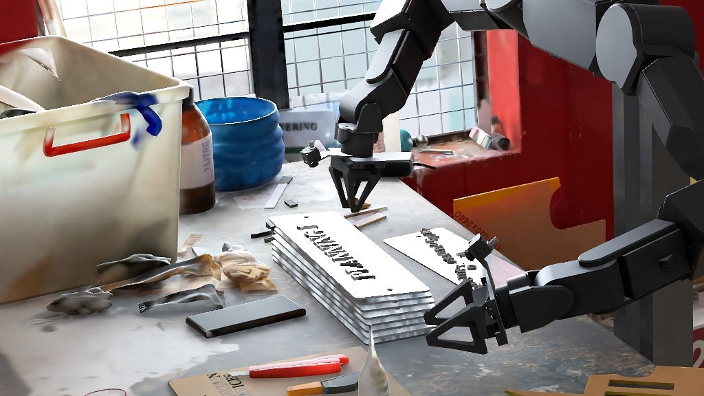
Can you tell how far pixel (66, 62) is from the camera in metres? Number only.
Answer: 3.55
Can you tell how far the white sign at (370, 261) is from the camera in metres? Number only.
Answer: 3.03
Can you tell how far the red utility knife at (326, 364) is from the camera in metres? Number only.
Answer: 2.77
Can you tell how far the black phone at (241, 315) is from the camera in metres? Number only.
Answer: 3.00
Can you tell how far pixel (37, 265) is from the camera in metres? Number only.
Answer: 3.13
Can you tell how far pixel (192, 296) is from the camera in metres? Number only.
Answer: 3.05
